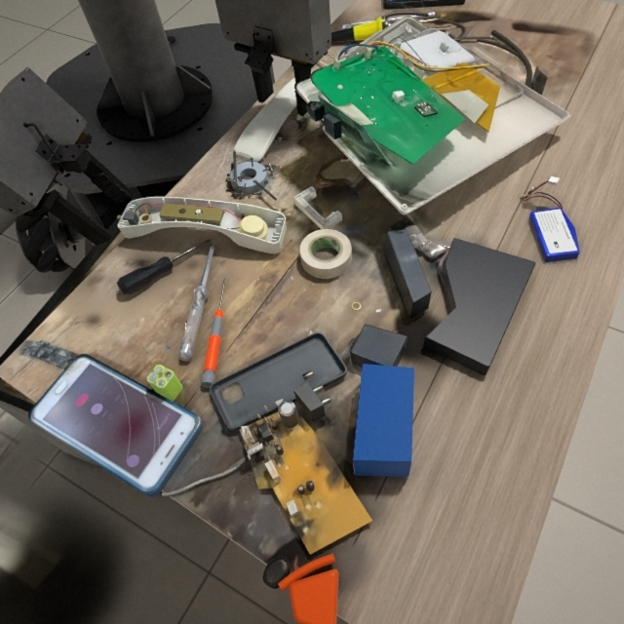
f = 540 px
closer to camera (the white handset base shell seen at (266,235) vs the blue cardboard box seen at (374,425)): the blue cardboard box
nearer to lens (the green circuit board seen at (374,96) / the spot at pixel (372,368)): the spot at pixel (372,368)
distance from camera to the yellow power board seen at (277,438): 52.5 cm
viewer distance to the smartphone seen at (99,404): 55.7 cm
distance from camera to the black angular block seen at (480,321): 56.3 cm
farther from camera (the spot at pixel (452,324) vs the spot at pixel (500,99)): the spot at pixel (500,99)
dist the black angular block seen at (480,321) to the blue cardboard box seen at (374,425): 16.8 cm
